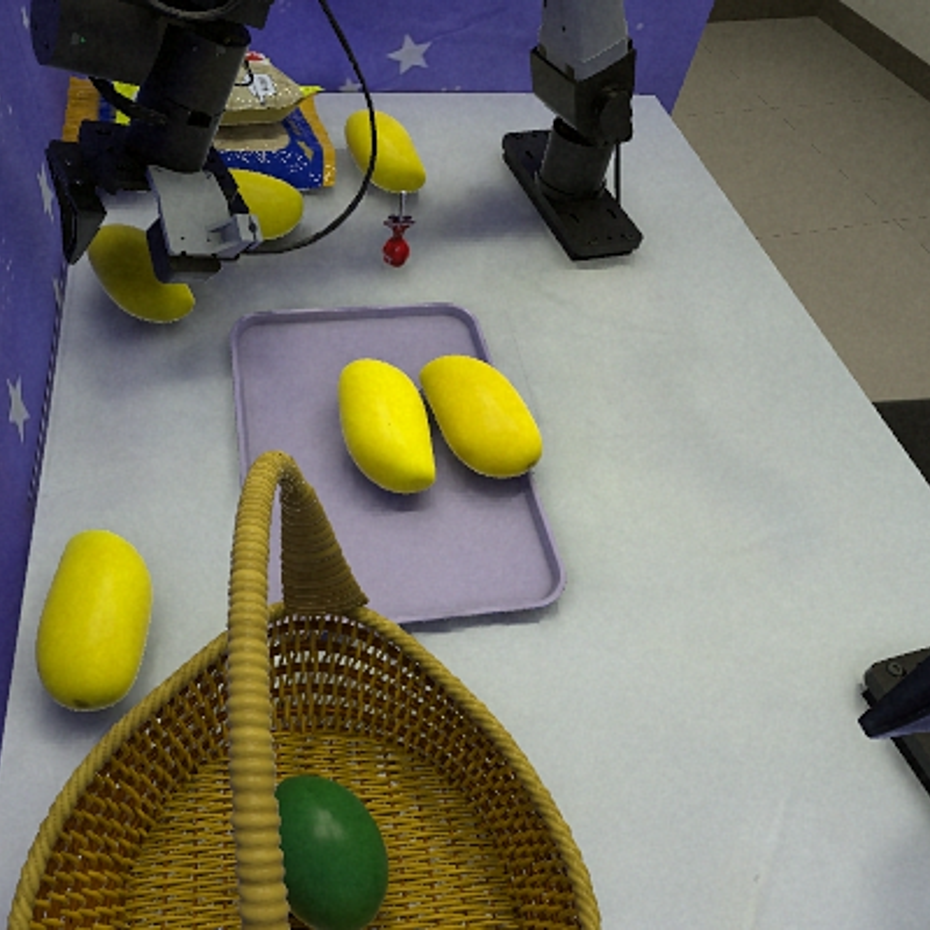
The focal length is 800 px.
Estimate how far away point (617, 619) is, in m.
0.531
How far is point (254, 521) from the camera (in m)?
0.232
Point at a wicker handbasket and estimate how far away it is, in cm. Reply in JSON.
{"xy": [308, 531], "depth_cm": 37.1}
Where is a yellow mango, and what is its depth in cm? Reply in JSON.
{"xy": [103, 584], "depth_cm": 45.8}
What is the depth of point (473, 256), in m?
0.758
